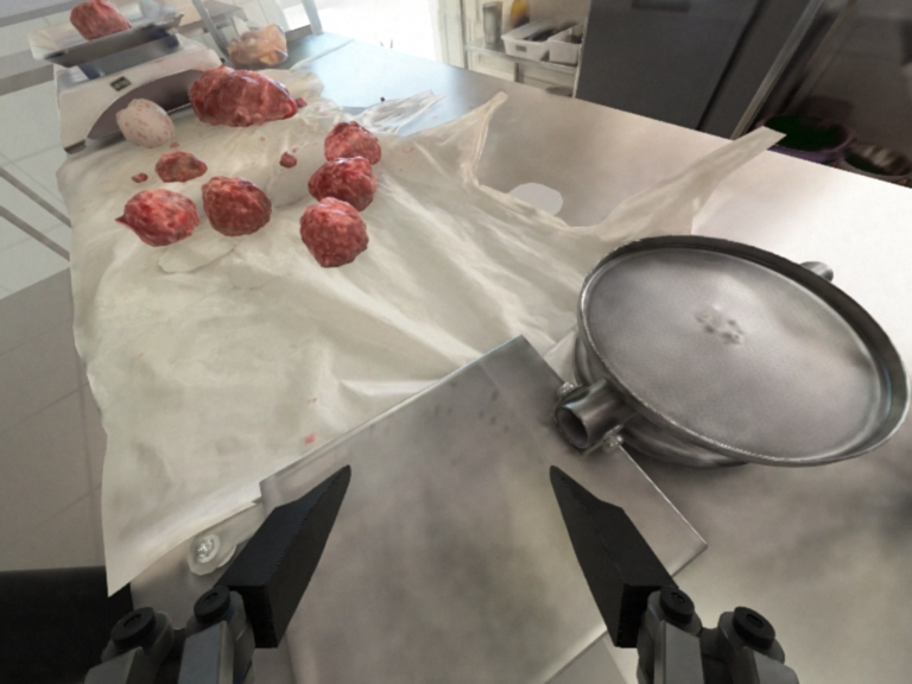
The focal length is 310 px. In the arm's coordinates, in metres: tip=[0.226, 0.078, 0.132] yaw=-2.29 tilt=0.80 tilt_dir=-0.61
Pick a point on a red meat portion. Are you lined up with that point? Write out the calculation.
Red meat portion: pixel (327, 222)
Spot straight below the gripper: (460, 481)
Offset right in the image ~ -0.130 m
Offset up in the image ~ 0.237 m
Image right, in the arm's axes = (cos(yaw), sin(yaw)) = (cos(-2.29), sin(-2.29)) = (-0.659, -0.752)
Image up, in the arm's axes = (-sin(yaw), cos(yaw)) = (0.752, -0.659)
Move = offset right * image right + offset up * image up = -0.130 * (-0.659, -0.752) + 0.237 * (0.752, -0.659) = (0.264, -0.058) m
Goal = tip + move = (0.226, 0.078) + (0.264, -0.058) = (0.490, 0.020) m
Length of the move = sqrt(0.264**2 + (-0.058)**2) = 0.270 m
Lined up (within 0.02 m)? 0.270 >= 0.02, so no
